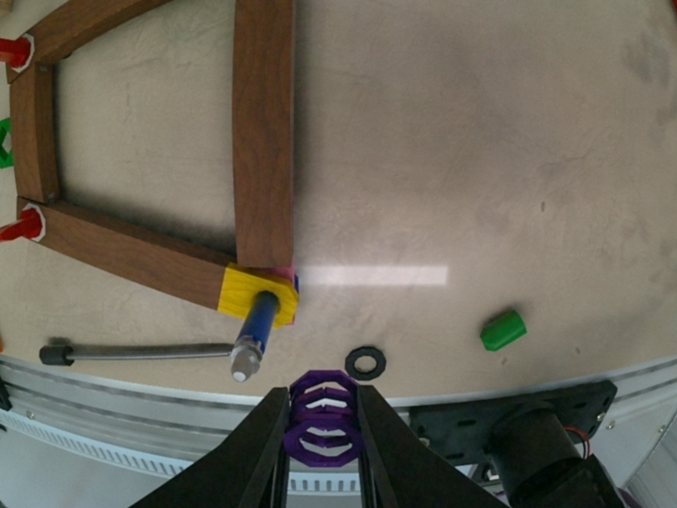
more distant: the dark brown wooden structure at x=31, y=116 or the rod at x=58, y=352	The rod.
point x=652, y=303/point x=245, y=369 closer to camera	Point x=245, y=369.
camera depth of point x=202, y=289	6.6 inches.
point x=207, y=343 distance from lens	8.1 inches.
the bolt at x=248, y=360 camera range	4.7 inches.
real distance the dark brown wooden structure at x=31, y=116 to the rod at x=58, y=352	6.7 inches.
